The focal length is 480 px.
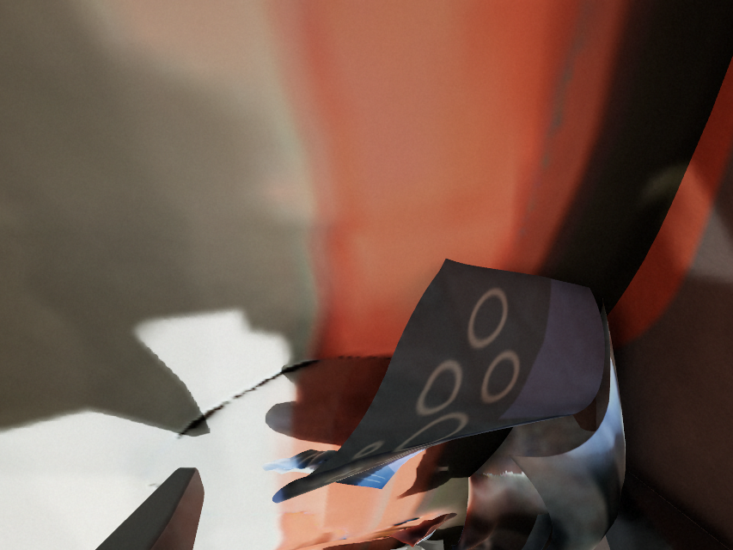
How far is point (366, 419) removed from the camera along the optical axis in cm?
8.2

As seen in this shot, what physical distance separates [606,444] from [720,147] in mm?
55

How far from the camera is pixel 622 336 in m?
0.104

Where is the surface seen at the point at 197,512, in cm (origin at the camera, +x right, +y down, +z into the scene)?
(-3.6, 5.0, 10.0)

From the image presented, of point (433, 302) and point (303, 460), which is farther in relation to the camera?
point (303, 460)

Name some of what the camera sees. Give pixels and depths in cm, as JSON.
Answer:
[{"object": "blue patterned packaging", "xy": [534, 373], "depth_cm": 9.1}]

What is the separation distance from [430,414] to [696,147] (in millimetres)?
63

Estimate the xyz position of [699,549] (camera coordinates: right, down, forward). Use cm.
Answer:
(5.5, 4.5, 8.0)

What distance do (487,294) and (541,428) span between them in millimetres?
62

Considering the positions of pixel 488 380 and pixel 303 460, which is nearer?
pixel 488 380

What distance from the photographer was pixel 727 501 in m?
0.083

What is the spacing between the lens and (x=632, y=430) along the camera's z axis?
0.333 feet

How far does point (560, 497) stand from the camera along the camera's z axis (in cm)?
8.7

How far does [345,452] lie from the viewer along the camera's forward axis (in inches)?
3.27

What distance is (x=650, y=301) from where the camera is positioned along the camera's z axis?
0.096 meters

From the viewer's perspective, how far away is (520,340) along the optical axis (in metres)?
0.090

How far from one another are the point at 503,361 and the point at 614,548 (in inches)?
1.86

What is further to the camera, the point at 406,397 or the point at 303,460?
the point at 303,460
